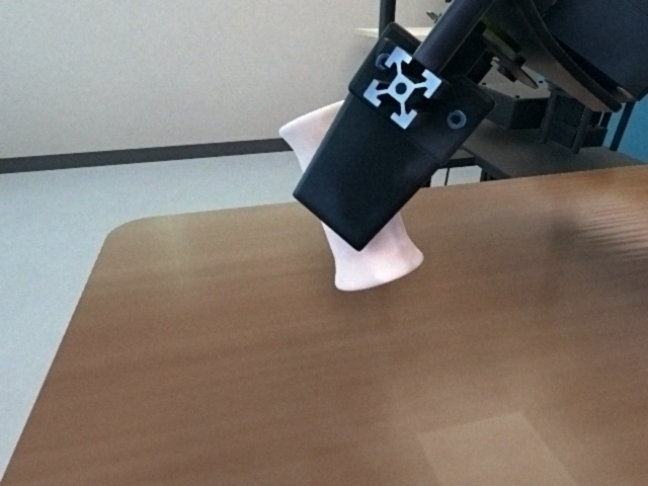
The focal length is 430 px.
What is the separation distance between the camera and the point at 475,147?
54.0 centimetres

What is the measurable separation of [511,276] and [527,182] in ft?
0.412

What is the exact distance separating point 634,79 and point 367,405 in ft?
0.343

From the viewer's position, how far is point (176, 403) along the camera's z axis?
0.425 feet

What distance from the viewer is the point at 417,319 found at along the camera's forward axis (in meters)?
0.163

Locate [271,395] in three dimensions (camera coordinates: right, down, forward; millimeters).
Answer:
(-16, 47, 132)

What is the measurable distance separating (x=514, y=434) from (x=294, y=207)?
0.171 metres

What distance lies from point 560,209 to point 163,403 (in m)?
0.231

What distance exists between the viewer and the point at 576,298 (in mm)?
174

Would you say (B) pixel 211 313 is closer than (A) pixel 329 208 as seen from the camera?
No

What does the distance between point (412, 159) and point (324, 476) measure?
0.081 metres

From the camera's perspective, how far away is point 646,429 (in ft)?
0.393

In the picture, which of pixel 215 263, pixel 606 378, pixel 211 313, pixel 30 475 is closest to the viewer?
pixel 30 475

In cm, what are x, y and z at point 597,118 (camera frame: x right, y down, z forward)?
(30.8, -13.9, 48.4)

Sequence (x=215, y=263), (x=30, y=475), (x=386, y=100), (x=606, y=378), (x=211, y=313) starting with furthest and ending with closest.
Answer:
(x=215, y=263) → (x=211, y=313) → (x=606, y=378) → (x=30, y=475) → (x=386, y=100)

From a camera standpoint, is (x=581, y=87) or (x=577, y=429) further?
(x=577, y=429)

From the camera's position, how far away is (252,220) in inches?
9.48

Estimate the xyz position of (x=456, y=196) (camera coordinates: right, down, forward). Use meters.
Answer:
(0.082, -0.029, 0.267)

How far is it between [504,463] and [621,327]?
0.268ft

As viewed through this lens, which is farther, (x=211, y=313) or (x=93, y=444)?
(x=211, y=313)

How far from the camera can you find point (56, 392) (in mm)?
134

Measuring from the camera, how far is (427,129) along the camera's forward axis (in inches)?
3.57

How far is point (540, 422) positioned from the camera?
0.122 m
